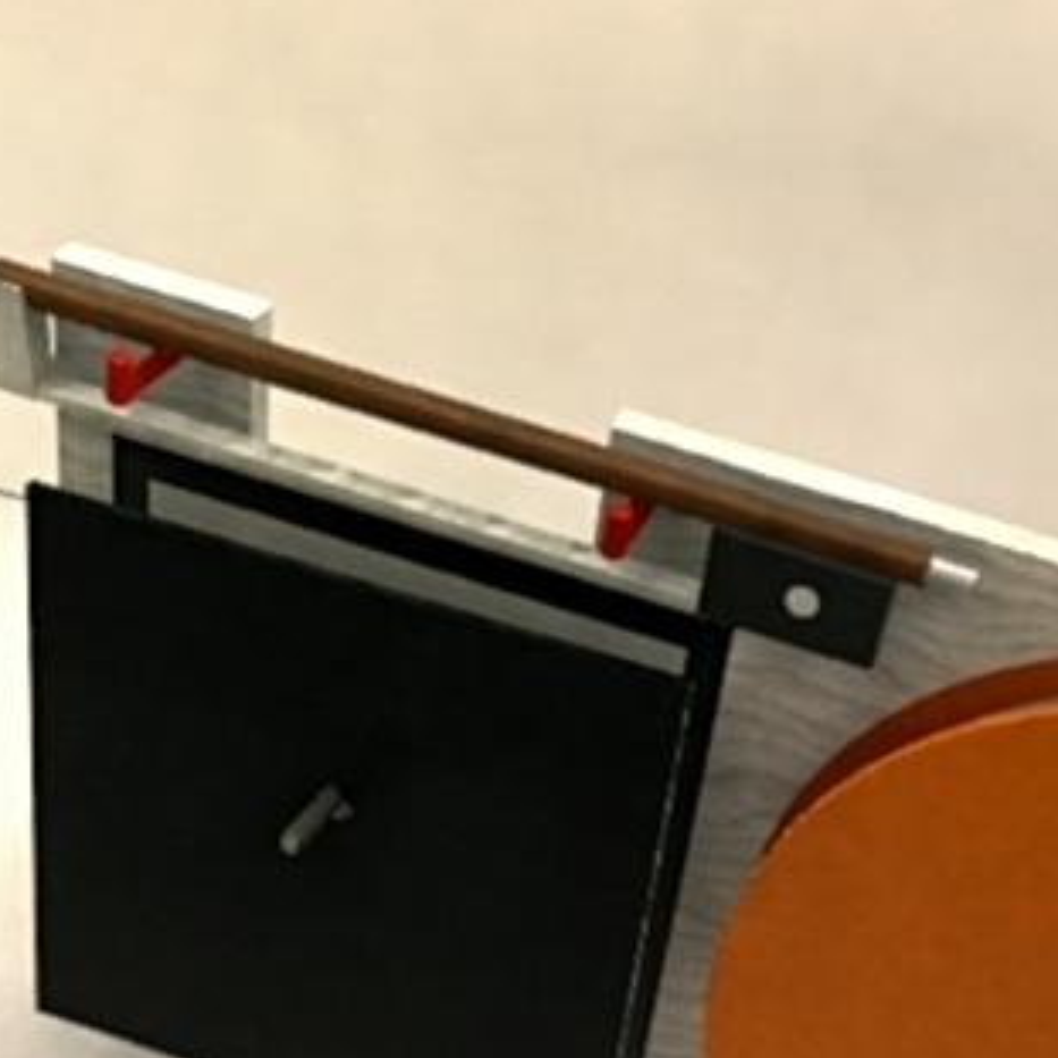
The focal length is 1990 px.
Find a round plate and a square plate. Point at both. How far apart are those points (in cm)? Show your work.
Round plate: pixel (889, 1012), depth ≈ 40.8 cm
Square plate: pixel (494, 944), depth ≈ 42.2 cm
Offset across the image ≈ 8.3 cm
Depth offset = 42.2 − 40.8 = 1.4 cm
Total distance = √(offset across the image² + depth offset²) = √(8.3² + 1.4²) = 8.4 cm
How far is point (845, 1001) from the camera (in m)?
0.410
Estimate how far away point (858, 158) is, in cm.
58.0
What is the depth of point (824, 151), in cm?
58.0
